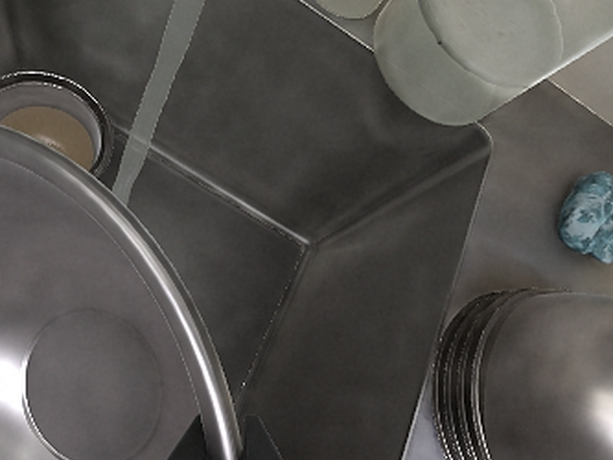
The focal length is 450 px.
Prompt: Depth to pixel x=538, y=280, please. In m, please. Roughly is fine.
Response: 0.41 meters.

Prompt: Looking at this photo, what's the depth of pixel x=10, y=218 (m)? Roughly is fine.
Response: 0.13 meters.

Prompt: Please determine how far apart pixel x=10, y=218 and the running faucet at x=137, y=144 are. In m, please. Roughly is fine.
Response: 0.17 meters.

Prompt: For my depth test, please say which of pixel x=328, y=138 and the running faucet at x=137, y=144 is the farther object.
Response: Pixel x=328, y=138.

